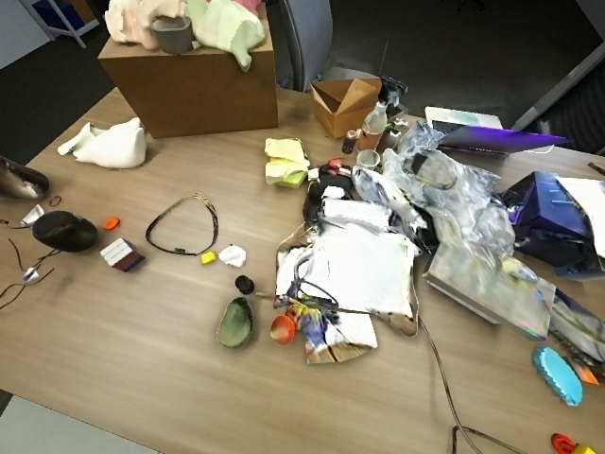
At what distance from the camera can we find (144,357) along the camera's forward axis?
493 mm

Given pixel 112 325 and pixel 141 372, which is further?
pixel 112 325

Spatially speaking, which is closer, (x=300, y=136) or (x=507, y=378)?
(x=507, y=378)

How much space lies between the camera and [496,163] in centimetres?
81.2

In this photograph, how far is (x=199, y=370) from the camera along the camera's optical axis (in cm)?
48.6

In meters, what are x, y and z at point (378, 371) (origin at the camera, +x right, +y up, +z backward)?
(0.176, -0.333, -0.498)

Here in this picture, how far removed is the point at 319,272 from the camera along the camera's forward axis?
589 millimetres

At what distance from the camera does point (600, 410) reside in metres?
0.481

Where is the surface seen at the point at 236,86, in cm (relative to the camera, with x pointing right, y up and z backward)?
(-20.9, 44.8, -68.8)

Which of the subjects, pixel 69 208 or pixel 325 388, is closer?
pixel 325 388

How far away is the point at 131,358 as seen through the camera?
49.1 centimetres

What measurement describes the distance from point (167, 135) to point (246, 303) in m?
0.691

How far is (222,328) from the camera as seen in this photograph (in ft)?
1.599

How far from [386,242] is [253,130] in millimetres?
643

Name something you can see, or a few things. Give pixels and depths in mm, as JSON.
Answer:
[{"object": "flat grey case", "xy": [476, 279], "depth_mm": 512}, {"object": "clear plastic bag", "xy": [464, 187], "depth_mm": 591}, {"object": "white papers", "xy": [356, 267], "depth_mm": 575}, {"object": "white cloth", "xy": [127, 143], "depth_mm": 725}, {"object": "cardboard box", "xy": [170, 109], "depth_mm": 711}]

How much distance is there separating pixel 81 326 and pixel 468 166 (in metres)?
1.077

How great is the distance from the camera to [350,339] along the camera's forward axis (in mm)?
508

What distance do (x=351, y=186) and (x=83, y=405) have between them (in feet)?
2.754
